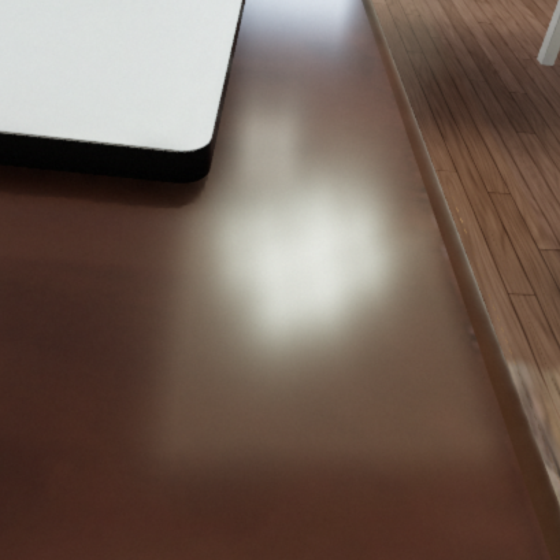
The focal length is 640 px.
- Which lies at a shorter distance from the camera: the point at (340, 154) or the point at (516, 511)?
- The point at (516, 511).
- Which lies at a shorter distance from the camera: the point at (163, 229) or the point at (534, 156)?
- The point at (163, 229).
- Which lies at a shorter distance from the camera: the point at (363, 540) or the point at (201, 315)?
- The point at (363, 540).
